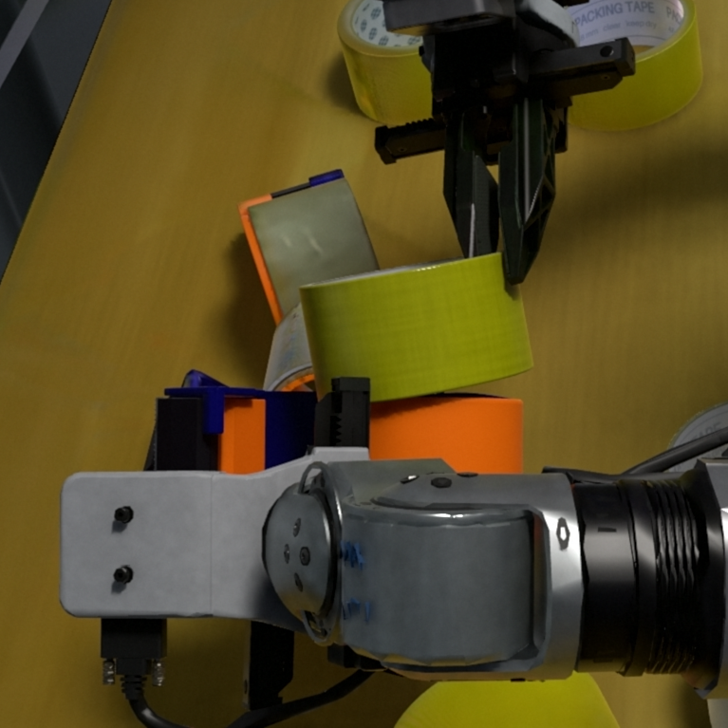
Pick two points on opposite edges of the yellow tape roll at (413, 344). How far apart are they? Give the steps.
Real size: about 8.4 cm
Edge pixels: (309, 348), (523, 311)
Size in pixels = sqrt((523 - 309)^2 + (348 - 311)^2) = 217 px
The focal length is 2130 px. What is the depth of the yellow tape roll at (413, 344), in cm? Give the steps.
Distance = focal length * real size / size in pixels = 2130 * 8.4 / 217 = 82.5 cm
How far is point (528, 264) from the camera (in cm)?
81.4
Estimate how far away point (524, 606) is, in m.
0.607
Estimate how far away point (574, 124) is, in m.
1.233
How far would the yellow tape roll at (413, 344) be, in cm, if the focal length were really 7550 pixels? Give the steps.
Distance = focal length * real size / size in pixels = 7550 * 8.4 / 217 = 292.3 cm
